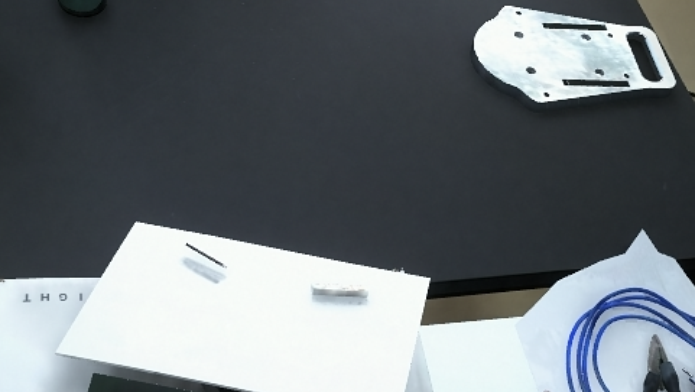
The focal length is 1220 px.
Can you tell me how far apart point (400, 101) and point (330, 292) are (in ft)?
1.65

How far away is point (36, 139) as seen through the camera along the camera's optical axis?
56.78 inches

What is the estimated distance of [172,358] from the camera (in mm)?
1056

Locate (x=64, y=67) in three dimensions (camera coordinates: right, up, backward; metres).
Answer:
(-0.355, 0.161, -1.525)

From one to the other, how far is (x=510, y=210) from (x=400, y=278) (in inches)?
13.65

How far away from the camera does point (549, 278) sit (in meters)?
1.47

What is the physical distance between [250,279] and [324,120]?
0.42 m

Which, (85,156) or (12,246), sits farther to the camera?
(85,156)

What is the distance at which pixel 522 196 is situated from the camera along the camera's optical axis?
1.53 metres

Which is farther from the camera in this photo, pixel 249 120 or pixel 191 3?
pixel 191 3

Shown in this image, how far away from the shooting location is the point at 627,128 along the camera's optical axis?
5.384 feet

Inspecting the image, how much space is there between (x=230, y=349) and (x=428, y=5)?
31.56 inches

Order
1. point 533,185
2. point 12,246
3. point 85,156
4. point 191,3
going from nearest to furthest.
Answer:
point 12,246
point 85,156
point 533,185
point 191,3

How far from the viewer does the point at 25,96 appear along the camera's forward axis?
58.37 inches

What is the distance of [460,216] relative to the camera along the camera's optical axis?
4.875ft

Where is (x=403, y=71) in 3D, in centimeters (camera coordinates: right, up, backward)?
(7.6, 16.7, -163.3)

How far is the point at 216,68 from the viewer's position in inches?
61.89
